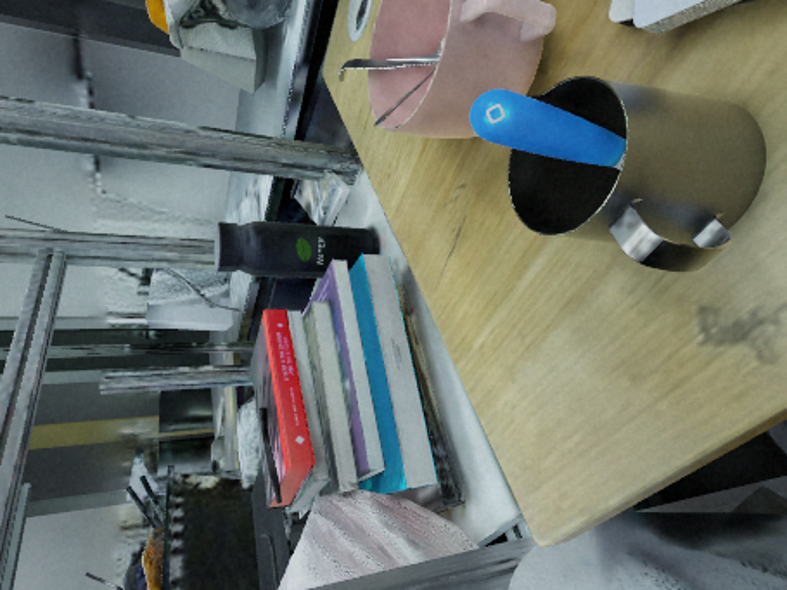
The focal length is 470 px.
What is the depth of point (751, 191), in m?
0.211
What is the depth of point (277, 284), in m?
1.743
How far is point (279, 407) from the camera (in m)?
0.572
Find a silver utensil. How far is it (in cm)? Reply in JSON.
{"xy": [358, 64], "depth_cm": 39.1}
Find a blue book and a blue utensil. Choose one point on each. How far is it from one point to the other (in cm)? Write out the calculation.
Blue book: pixel (402, 442), depth: about 49.9 cm
Blue utensil: pixel (566, 130), depth: about 21.6 cm
Difference in the image plane: about 23.5 cm
Depth difference = 49.9 - 21.6 = 28.3 cm
Total distance = sqrt(difference in the image plane^2 + depth difference^2) = sqrt(23.5^2 + 28.3^2) = 36.8 cm
